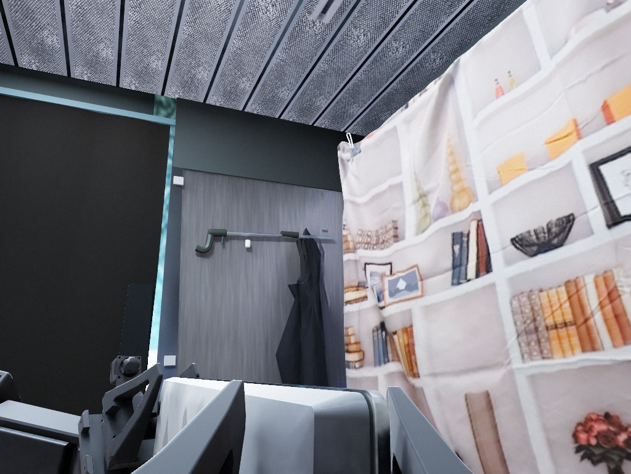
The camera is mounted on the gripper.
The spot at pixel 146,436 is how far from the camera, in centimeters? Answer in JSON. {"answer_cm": 42.7}
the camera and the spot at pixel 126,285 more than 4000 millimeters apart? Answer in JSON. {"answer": false}
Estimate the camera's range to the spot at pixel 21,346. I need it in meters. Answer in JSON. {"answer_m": 1.672}
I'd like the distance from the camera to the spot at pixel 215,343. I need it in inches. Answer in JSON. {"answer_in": 78.3}
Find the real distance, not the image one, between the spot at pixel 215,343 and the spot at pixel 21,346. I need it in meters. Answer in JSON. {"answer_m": 0.729}
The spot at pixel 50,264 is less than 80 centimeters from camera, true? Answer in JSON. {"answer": false}
